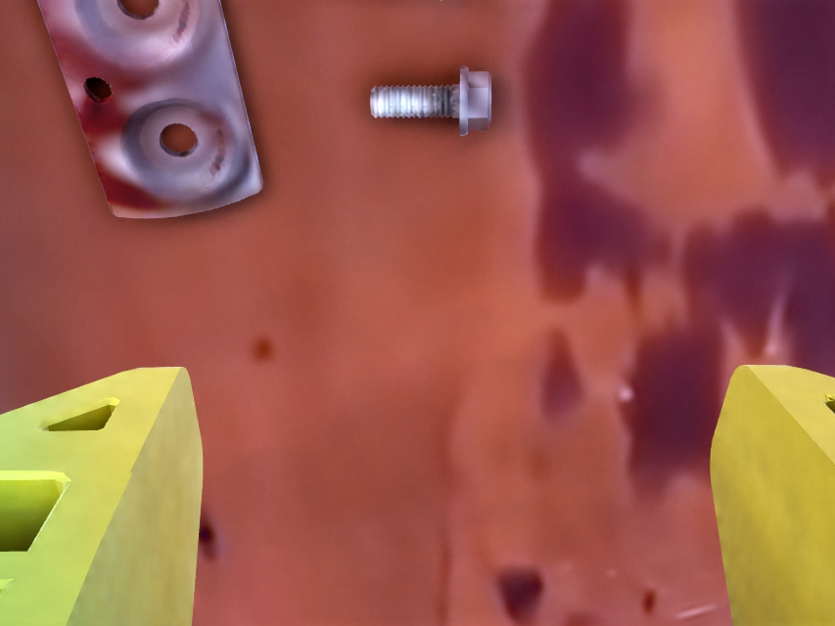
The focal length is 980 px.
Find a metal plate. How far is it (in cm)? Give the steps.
Position in the image: (137, 61)
Edges: (131, 12), (180, 216)
Size in pixels = √((180 - 131)² + (216 - 12)²) = 210 px
Actual size ≈ 3.7 cm
Depth = focal length × actual size / size in pixels = 980 × 3.7 / 210 = 17.3 cm
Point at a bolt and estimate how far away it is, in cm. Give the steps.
Position in the image: (477, 110)
Edges: (370, 100), (491, 100)
Size in pixels = 491 - 370 = 121 px
Actual size ≈ 2.2 cm
Depth = focal length × actual size / size in pixels = 980 × 2.2 / 121 = 17.8 cm
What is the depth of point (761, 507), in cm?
8.3
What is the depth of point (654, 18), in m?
0.179
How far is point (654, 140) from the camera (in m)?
0.194
